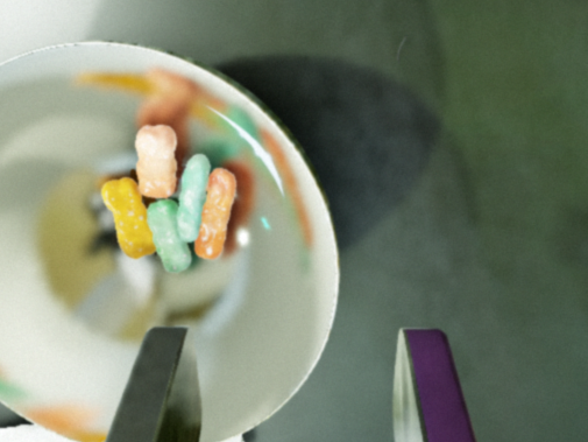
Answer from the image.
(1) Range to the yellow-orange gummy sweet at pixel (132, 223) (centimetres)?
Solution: approximately 21.4cm
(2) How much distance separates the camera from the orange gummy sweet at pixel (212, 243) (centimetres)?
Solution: approximately 21.4cm
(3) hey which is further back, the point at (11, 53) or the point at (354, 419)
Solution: the point at (354, 419)
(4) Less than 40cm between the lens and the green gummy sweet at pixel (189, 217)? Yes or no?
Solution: yes
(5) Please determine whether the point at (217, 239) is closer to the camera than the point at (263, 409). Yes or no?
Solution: no
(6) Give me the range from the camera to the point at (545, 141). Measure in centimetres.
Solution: approximately 19.8cm
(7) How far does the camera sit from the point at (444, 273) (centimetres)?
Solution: approximately 21.8cm
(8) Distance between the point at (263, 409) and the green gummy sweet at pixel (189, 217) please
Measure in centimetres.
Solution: approximately 7.3cm
